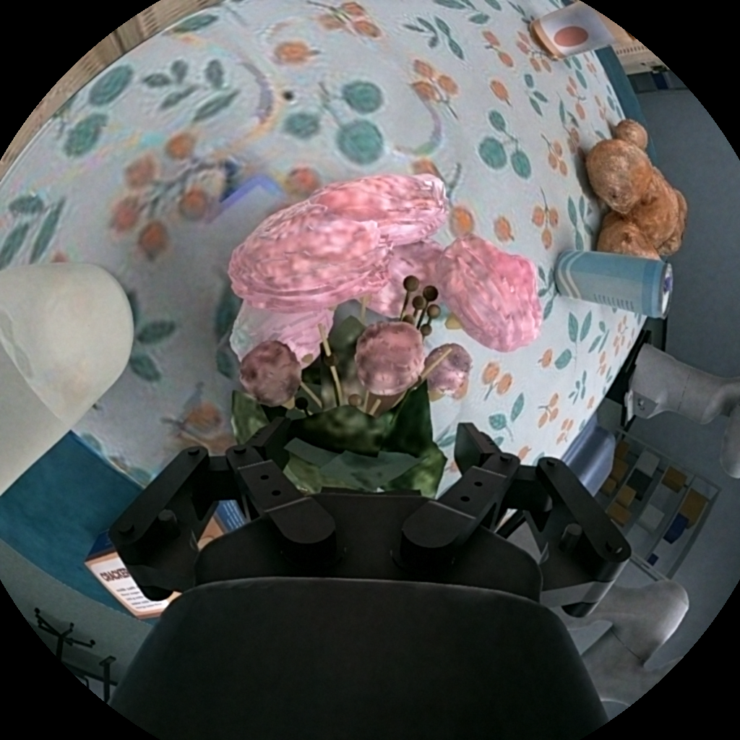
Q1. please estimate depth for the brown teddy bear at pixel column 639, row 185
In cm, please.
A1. 18.0

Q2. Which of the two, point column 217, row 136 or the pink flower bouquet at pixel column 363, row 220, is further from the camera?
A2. point column 217, row 136

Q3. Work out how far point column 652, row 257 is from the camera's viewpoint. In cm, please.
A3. 21.2

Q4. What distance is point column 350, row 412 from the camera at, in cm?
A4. 12.8

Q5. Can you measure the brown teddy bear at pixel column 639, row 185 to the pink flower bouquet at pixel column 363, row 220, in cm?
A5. 35.5

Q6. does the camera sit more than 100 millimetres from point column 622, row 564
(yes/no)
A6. no

